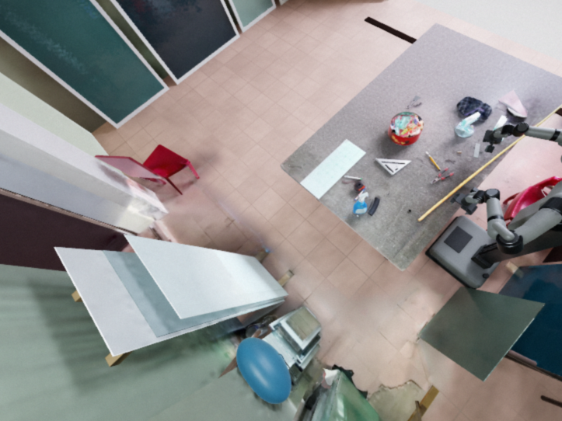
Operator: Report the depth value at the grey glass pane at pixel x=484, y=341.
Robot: 1.19 m
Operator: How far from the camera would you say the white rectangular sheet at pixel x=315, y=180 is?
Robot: 1.72 m
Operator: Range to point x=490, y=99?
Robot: 1.57 m
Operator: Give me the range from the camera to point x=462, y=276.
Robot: 1.63 m
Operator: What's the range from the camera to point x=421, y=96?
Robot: 1.75 m
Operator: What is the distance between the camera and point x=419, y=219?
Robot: 1.38 m
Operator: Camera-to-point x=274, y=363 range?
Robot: 1.25 m
